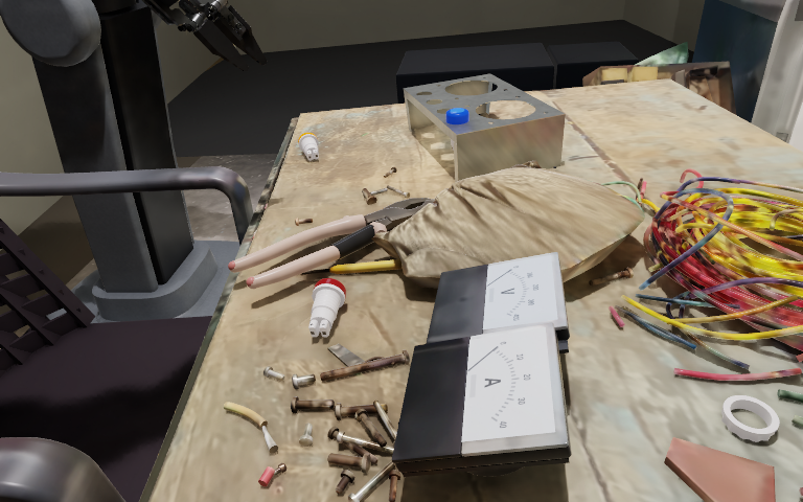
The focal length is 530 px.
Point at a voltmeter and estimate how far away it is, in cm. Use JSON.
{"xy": [533, 294], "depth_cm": 34.8}
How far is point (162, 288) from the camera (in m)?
1.149
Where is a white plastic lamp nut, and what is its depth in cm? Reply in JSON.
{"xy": [735, 401], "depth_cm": 31.9}
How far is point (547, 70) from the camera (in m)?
2.126
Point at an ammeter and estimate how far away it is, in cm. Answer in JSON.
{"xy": [494, 429], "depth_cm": 26.4}
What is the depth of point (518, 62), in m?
2.207
